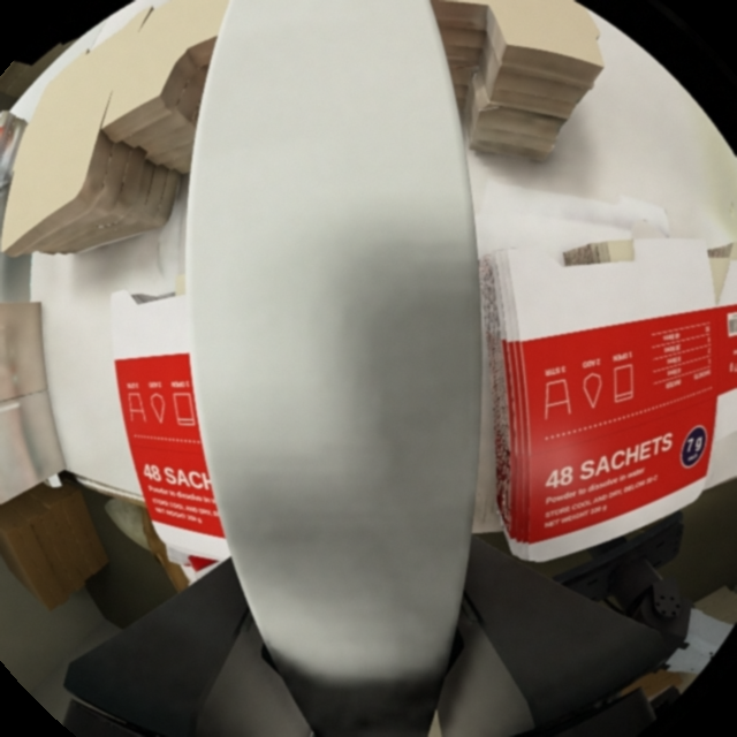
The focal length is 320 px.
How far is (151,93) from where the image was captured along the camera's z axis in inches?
5.72

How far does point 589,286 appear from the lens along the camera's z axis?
0.191 metres

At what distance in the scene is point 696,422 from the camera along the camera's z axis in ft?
0.620

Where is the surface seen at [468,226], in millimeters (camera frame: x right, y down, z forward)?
(9, -13, 28)

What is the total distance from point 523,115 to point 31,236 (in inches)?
19.19

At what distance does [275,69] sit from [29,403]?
0.635 metres

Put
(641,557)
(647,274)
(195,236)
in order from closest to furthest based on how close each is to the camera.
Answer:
(195,236), (647,274), (641,557)

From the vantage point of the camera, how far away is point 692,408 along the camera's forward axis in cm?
18.8

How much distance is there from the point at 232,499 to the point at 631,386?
277 millimetres

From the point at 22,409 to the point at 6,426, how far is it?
45mm

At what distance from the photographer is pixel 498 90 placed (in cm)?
16.4

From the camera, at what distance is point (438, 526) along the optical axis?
32 mm

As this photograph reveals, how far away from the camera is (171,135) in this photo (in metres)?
0.203

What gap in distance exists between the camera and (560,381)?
20.4 centimetres

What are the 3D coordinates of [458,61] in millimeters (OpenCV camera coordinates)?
(75, -256, 176)

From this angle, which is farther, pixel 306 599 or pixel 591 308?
pixel 591 308

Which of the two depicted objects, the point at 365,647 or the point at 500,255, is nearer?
the point at 365,647
